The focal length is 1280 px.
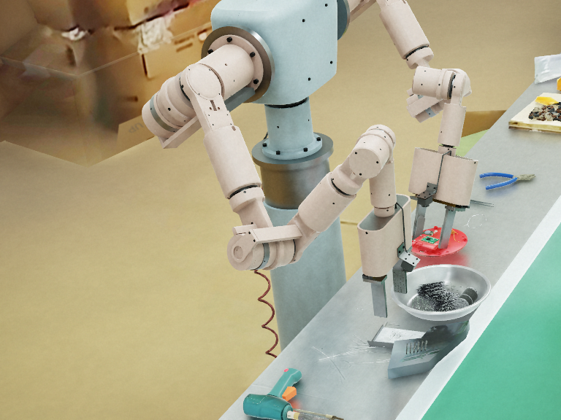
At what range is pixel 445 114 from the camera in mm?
2645

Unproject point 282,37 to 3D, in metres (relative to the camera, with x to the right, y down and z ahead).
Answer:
(0.004, -0.352, 2.595)

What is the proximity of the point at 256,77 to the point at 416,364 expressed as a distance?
68.4cm

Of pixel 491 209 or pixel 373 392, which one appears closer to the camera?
pixel 373 392

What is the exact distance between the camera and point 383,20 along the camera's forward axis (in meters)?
2.971

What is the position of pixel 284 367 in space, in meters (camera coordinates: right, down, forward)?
(0.008, 0.294, 2.385)

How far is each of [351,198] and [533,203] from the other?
767mm

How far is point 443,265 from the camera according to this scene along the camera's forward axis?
258.8cm

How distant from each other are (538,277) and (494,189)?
1.421ft

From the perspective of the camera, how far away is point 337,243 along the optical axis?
9.564 ft

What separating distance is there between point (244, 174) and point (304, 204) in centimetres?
12.7

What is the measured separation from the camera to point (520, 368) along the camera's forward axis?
7.523ft

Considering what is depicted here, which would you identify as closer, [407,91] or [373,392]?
[373,392]

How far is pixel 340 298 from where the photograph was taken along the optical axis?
2594mm

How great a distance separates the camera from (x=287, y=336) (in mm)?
3003

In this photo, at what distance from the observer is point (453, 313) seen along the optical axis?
7.981 feet

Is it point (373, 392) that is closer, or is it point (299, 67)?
point (373, 392)
